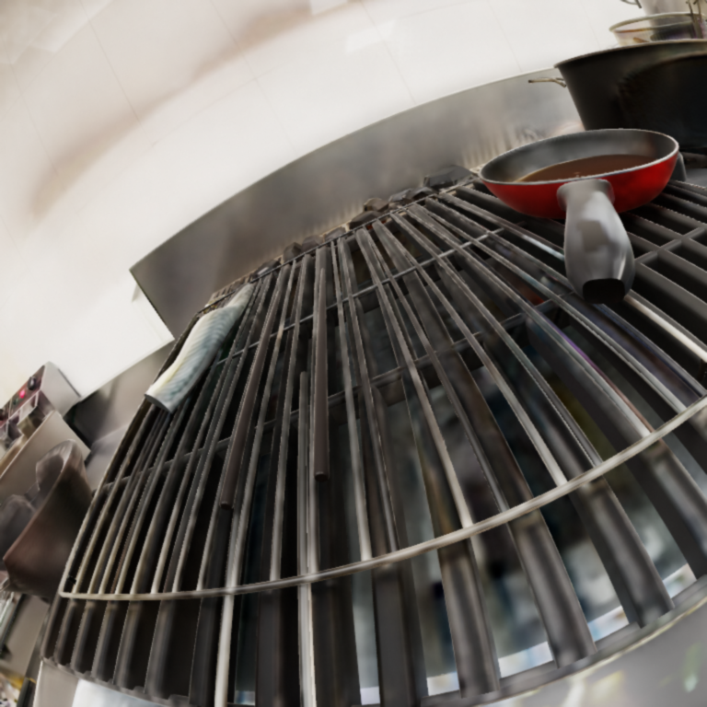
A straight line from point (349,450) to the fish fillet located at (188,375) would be 0.136 meters long.
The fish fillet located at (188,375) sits 0.258 meters from the camera.
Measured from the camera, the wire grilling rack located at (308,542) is 0.113 meters away.
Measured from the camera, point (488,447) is 0.122 meters away.
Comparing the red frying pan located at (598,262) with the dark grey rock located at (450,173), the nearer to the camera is the red frying pan.
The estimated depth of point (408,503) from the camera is 0.175 meters.
